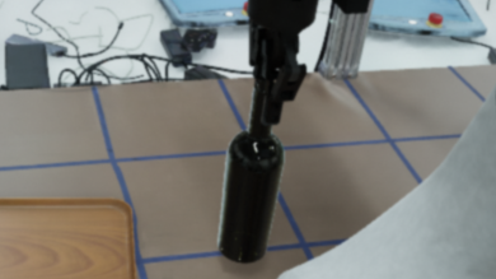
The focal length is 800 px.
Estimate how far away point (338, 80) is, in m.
1.549
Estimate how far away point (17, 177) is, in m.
1.243
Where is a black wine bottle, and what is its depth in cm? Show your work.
Position in the image: (252, 171)
Endpoints: (225, 166), (280, 177)
Apparent size = √((280 − 225)² + (177 − 166)²) = 56 px
True size ≈ 6.9 cm
Depth = focal length × true size / apparent size = 800 × 6.9 / 56 = 98.6 cm
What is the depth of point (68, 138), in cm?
133.8
